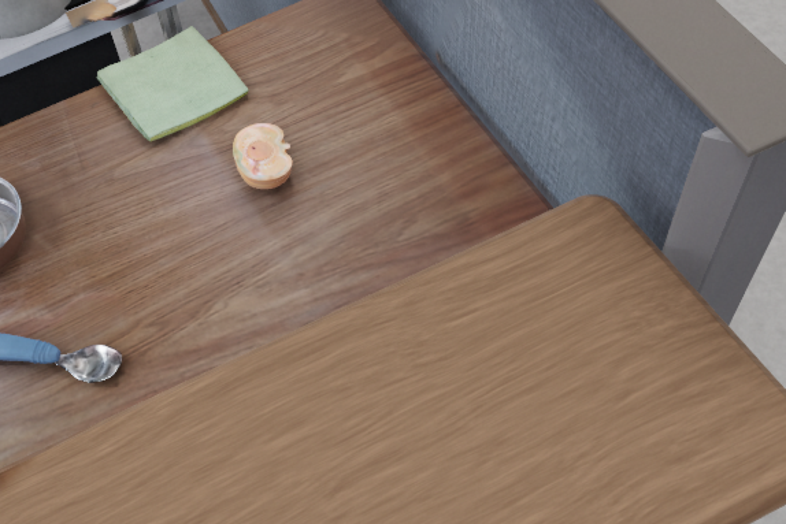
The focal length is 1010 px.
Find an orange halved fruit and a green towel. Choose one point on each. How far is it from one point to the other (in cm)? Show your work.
Orange halved fruit: at (263, 152), depth: about 83.6 cm
Green towel: at (192, 64), depth: about 93.9 cm
Offset in the image plane: about 11.7 cm
Depth offset = 93.9 - 83.6 = 10.3 cm
Straight-line distance = sqrt(offset in the image plane^2 + depth offset^2) = sqrt(11.7^2 + 10.3^2) = 15.6 cm
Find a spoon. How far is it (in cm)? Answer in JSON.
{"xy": [103, 367], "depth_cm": 77.7}
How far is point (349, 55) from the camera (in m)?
0.927
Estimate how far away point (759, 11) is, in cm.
173.3
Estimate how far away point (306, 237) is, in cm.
82.0
